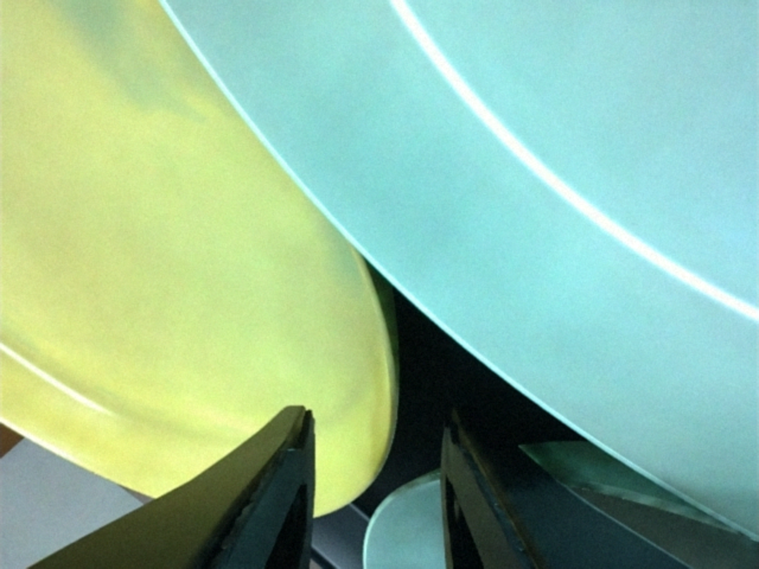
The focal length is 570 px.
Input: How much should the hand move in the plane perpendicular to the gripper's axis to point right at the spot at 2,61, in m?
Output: left 0.069 metres / up 0.055 metres
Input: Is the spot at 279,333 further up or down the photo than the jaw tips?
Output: up
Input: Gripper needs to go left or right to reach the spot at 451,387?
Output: right
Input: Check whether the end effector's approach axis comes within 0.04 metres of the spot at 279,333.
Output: yes
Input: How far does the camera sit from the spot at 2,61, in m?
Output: 0.105 metres
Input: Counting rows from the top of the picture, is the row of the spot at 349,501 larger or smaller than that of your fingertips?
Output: larger
